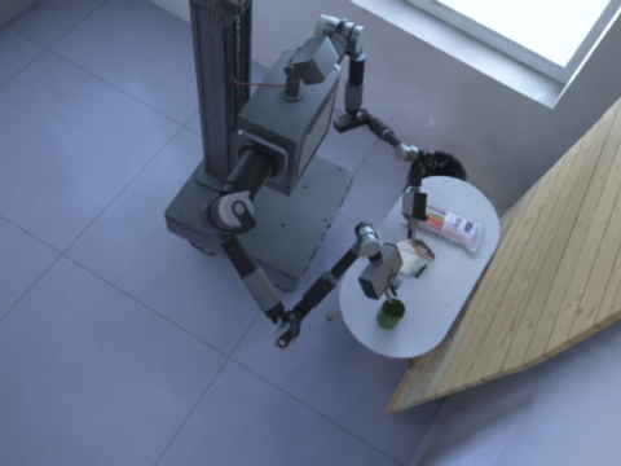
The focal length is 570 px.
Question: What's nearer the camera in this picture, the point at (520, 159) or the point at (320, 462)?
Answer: point at (320, 462)

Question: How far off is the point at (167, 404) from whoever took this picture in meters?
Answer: 2.1

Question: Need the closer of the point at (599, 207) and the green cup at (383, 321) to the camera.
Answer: point at (599, 207)

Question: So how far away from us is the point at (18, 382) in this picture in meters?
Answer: 2.1

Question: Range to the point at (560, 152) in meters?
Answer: 2.3

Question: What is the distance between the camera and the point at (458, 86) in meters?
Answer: 2.3

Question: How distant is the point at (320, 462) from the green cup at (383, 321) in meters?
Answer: 0.6

